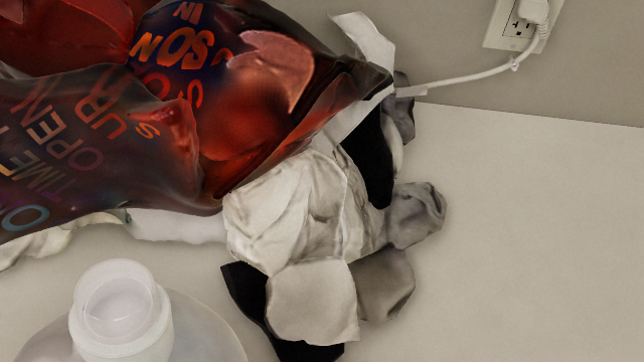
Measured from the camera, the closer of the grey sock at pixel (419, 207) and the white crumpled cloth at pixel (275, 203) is the white crumpled cloth.
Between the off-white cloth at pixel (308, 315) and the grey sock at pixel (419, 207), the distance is 195 mm.
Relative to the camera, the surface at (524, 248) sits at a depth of 846 mm.
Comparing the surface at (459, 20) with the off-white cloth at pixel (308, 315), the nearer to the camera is the off-white cloth at pixel (308, 315).
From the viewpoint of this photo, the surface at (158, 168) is 631 mm away.
